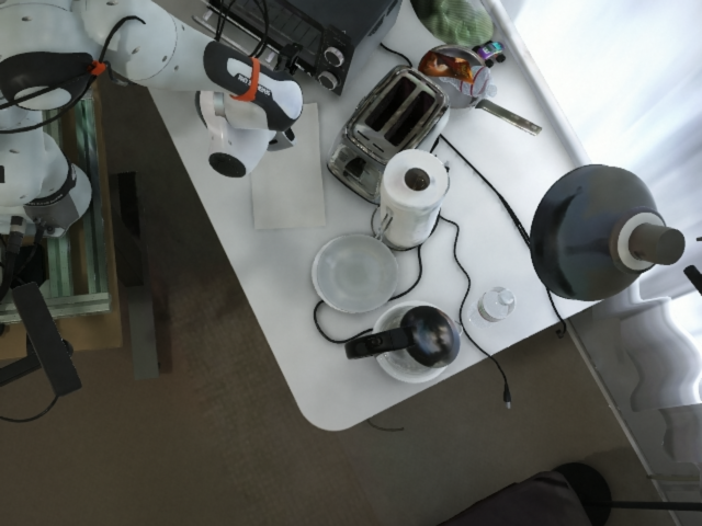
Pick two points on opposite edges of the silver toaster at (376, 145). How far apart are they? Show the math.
Actual span ≈ 28.5 cm
Endpoints: (341, 181), (437, 85)
Apparent span = √((437 - 341)² + (181 - 85)²) = 136 px
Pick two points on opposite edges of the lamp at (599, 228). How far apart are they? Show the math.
Actual span ≈ 19.6 cm
Endpoints: (533, 264), (654, 200)
Apparent span = √((654 - 533)² + (264 - 200)²) = 137 px
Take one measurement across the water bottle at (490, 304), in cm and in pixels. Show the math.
Actual span ≈ 6.5 cm
Endpoints: (483, 294), (501, 320)
Apparent span = √((501 - 483)² + (320 - 294)²) = 32 px
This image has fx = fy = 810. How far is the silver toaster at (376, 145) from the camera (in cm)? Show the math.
Depth = focal length × actual span / apparent span = 810 × 28.5 / 136 = 169.7 cm
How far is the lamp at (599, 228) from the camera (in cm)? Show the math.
Depth = focal length × actual span / apparent span = 810 × 19.6 / 137 = 115.9 cm
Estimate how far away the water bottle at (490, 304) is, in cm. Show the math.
Depth = focal length × actual span / apparent span = 810 × 6.5 / 32 = 164.5 cm
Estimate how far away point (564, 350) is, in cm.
247.8
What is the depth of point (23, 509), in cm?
222.2
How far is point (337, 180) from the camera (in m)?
1.750
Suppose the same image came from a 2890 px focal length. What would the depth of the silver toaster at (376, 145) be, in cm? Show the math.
Depth = focal length × actual span / apparent span = 2890 × 28.5 / 136 = 605.6 cm
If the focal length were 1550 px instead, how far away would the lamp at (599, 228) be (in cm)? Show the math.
Depth = focal length × actual span / apparent span = 1550 × 19.6 / 137 = 221.8 cm
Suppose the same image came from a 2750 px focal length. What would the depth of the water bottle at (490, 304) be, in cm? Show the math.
Depth = focal length × actual span / apparent span = 2750 × 6.5 / 32 = 558.6 cm
